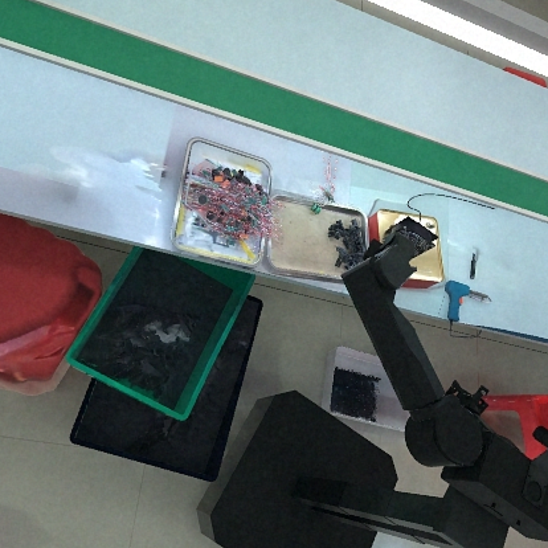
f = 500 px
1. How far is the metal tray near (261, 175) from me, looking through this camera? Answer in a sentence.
Along the camera's viewing axis, the metal tray near (261, 175) is 5.3 ft out.
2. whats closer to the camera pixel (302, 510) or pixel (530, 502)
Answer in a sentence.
Of pixel (302, 510) and pixel (530, 502), the one in front from the camera's view is pixel (530, 502).
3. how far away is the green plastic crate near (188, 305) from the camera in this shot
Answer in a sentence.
From the lens, the green plastic crate near (188, 305) is about 6.1 ft away.
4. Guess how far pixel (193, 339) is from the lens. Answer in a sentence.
From the viewpoint of this photo, pixel (193, 339) is 5.9 ft away.
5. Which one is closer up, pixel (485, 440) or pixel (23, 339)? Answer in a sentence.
For pixel (485, 440) versus pixel (23, 339), closer to the camera is pixel (485, 440).
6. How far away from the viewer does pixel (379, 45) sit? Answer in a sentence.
Pixel (379, 45) is at a depth of 6.6 ft.
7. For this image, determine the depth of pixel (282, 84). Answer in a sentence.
The image puts pixel (282, 84) at a depth of 5.7 ft.
